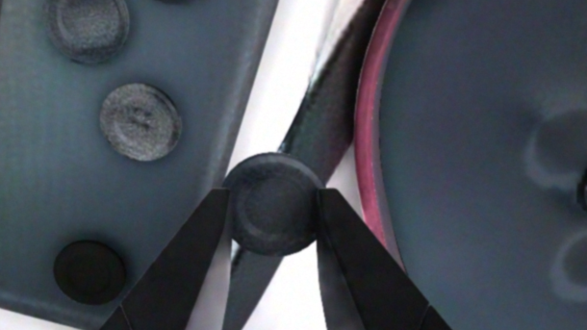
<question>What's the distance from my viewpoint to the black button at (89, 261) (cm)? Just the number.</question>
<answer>14.1</answer>
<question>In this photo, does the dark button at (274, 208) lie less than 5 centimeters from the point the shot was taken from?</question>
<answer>No.</answer>
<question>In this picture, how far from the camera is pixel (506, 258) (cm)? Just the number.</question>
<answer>15.6</answer>
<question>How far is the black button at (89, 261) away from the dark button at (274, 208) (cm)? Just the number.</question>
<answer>8.3</answer>
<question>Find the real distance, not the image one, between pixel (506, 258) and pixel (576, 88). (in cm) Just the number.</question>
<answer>6.2</answer>
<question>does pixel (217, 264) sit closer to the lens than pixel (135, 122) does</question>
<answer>Yes.</answer>
